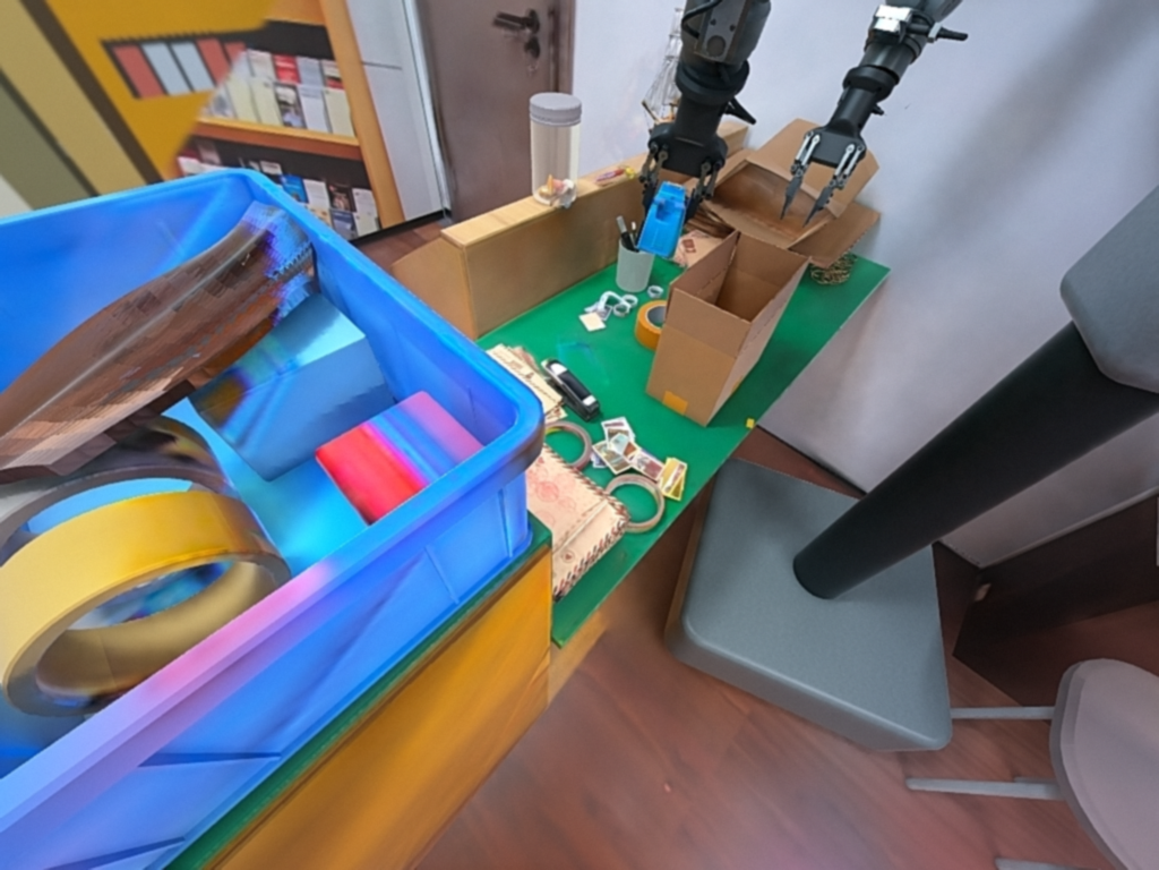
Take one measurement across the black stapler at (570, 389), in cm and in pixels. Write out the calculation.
Actual size ~ 13.1 cm
Endpoints: (543, 360), (595, 417)
Size in pixels = sqrt((595 - 543)**2 + (417 - 360)**2) = 77 px
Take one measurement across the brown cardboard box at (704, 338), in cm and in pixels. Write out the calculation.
Actual size ~ 31.2 cm
Endpoints: (669, 407), (758, 237)
Size in pixels = sqrt((758 - 669)**2 + (407 - 237)**2) = 192 px
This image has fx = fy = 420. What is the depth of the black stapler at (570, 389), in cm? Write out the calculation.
Depth = focal length * actual size / size in pixels = 420 * 13.1 / 77 = 71.5 cm
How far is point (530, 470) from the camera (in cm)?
49.8
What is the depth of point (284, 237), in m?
0.272
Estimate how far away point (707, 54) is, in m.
0.373
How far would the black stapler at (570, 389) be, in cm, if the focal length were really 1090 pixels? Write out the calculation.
Depth = focal length * actual size / size in pixels = 1090 * 13.1 / 77 = 185.4 cm
